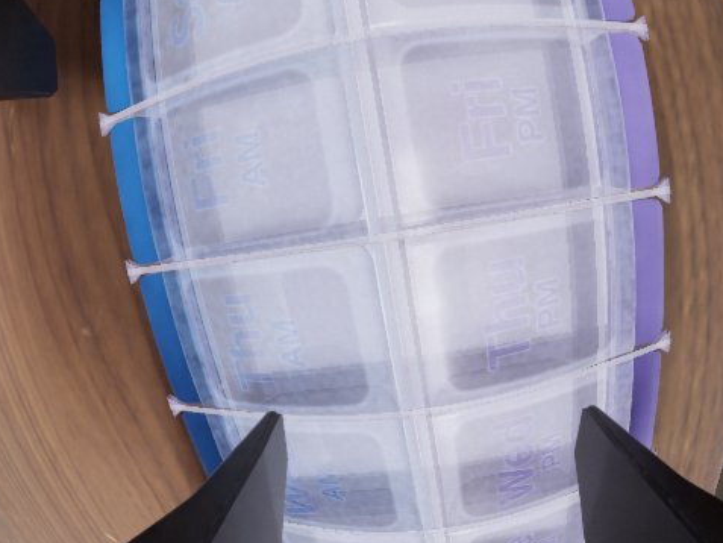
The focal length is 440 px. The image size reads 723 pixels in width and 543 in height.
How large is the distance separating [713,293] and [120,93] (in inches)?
5.77

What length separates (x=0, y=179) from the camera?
0.340ft

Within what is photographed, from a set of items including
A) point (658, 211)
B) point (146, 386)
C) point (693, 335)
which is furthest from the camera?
point (146, 386)

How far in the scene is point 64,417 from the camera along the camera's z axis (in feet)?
0.399

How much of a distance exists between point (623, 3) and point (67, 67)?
5.23 inches

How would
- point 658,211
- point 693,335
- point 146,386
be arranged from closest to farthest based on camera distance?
point 658,211
point 693,335
point 146,386

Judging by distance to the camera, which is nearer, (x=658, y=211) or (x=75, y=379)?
(x=658, y=211)

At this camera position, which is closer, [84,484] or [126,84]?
[126,84]

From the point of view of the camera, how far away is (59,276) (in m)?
0.108

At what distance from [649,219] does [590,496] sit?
2.15 inches

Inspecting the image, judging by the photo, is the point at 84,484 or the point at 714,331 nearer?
the point at 714,331

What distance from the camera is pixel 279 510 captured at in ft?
0.246

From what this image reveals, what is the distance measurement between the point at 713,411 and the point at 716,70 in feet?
0.312

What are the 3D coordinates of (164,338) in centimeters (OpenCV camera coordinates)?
(-4.3, 1.5, 8.9)

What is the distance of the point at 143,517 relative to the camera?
0.129m

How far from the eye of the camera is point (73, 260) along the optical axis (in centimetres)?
10.6

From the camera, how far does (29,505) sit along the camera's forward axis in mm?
142

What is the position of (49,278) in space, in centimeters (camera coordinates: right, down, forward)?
(-9.2, 0.3, 10.9)

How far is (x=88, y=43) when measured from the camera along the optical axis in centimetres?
9.1

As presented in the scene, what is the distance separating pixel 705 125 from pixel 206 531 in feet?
0.415

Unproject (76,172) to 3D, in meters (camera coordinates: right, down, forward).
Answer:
(-0.077, -0.026, 0.100)

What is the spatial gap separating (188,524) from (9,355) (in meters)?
0.122

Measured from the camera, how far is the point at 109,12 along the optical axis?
73 millimetres
